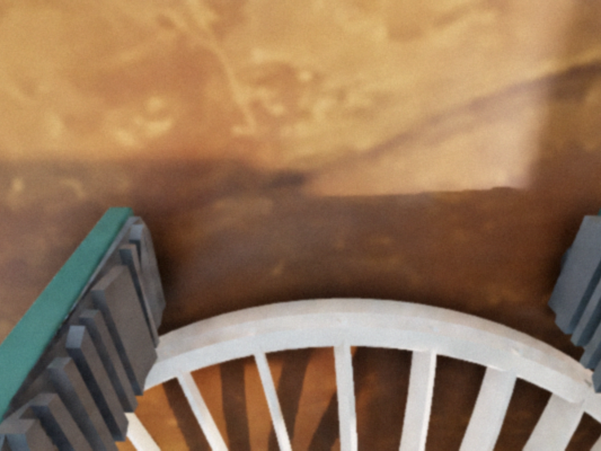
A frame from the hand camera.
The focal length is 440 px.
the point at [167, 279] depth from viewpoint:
9.6 cm.
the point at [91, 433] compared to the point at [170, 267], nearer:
The point at [91, 433].
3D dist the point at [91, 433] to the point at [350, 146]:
6.3 cm.
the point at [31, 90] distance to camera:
8.4 cm.
